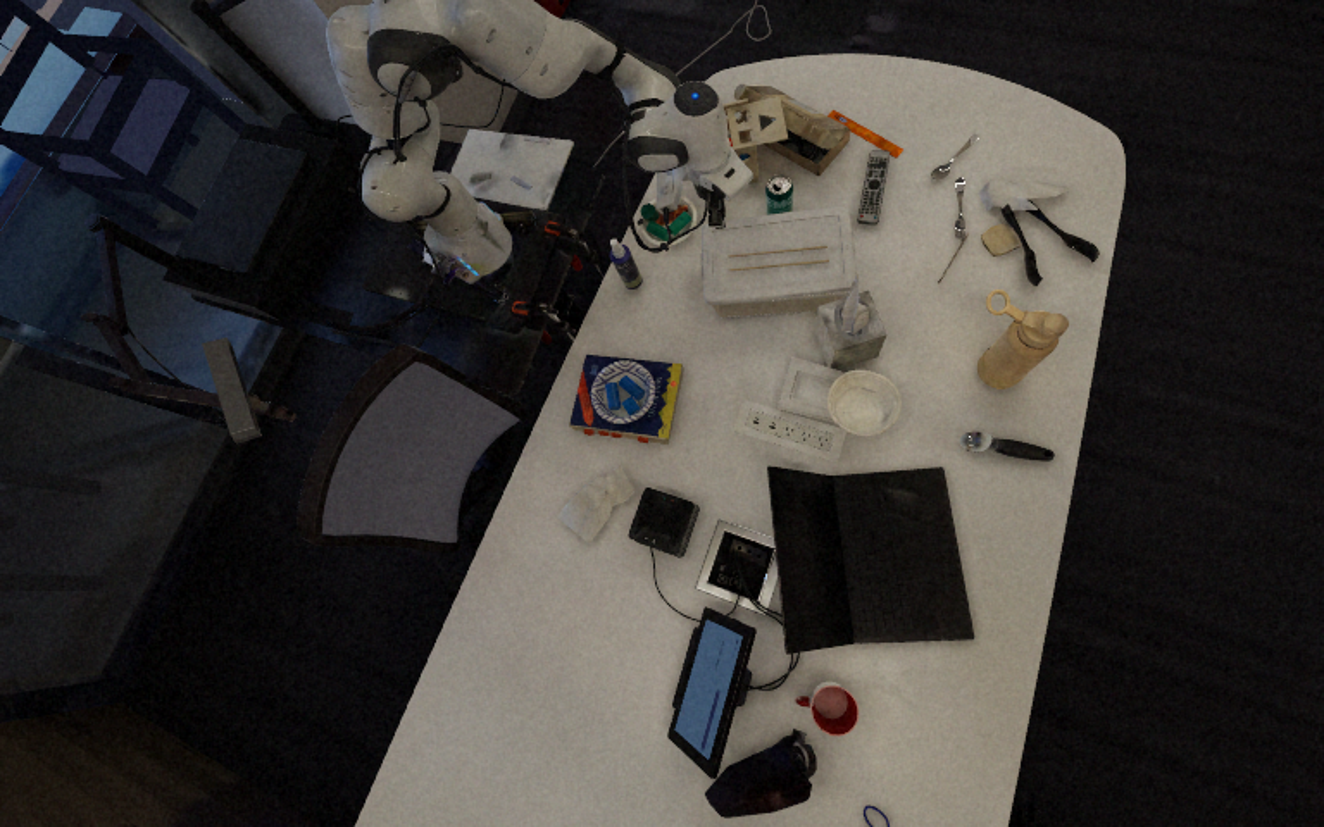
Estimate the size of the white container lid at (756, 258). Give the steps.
Physical span ≈ 33.6 cm
Endpoints: (702, 265), (854, 246)
Span in the image = √((854 - 702)² + (265 - 246)²) = 153 px
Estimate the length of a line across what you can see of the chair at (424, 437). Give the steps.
Physical span ≈ 44.2 cm
Endpoints: (375, 546), (456, 368)
Span in the image = √((456 - 375)² + (546 - 368)²) = 196 px
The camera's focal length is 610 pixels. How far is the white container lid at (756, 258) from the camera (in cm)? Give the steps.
Distance from the camera = focal length · physical span / span in the image = 610 · 33.6 / 153 = 134.0 cm
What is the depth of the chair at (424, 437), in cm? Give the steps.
Distance from the camera = focal length · physical span / span in the image = 610 · 44.2 / 196 = 137.6 cm
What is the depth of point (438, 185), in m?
1.183
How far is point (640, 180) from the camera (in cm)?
255.8
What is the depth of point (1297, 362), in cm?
191.3
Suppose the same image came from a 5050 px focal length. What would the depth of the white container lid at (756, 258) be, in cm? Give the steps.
Distance from the camera = focal length · physical span / span in the image = 5050 · 33.6 / 153 = 1109.0 cm
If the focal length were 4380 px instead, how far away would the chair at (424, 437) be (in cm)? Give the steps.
Distance from the camera = focal length · physical span / span in the image = 4380 · 44.2 / 196 = 987.7 cm
